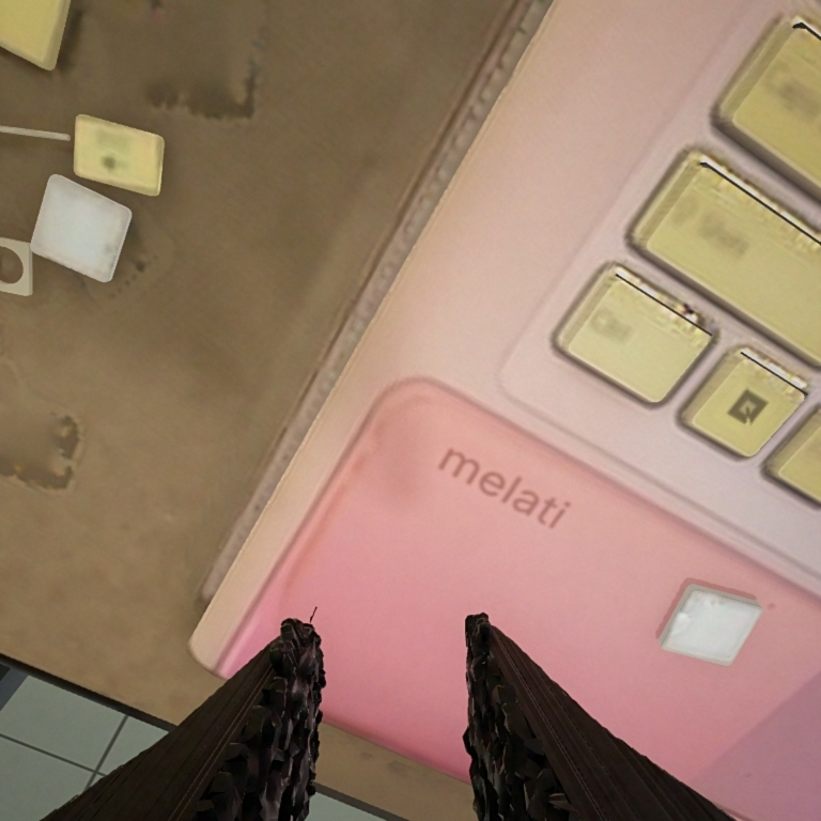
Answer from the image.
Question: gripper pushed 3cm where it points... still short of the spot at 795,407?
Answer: No

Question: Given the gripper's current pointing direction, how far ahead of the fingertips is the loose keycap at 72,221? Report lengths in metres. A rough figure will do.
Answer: 0.04m

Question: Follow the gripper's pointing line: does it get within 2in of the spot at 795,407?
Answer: No

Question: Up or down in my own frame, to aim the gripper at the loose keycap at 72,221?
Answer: Up

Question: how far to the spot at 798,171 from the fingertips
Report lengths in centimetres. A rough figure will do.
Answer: 9cm

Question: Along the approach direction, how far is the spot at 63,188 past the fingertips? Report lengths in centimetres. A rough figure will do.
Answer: 4cm

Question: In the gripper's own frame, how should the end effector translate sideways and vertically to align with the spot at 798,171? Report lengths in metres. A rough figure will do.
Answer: 0.06m right, then 0.07m up

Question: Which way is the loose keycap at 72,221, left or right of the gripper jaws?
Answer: Left

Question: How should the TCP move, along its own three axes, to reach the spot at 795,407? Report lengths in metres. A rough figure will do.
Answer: 0.07m right, then 0.03m up, then 0.02m forward

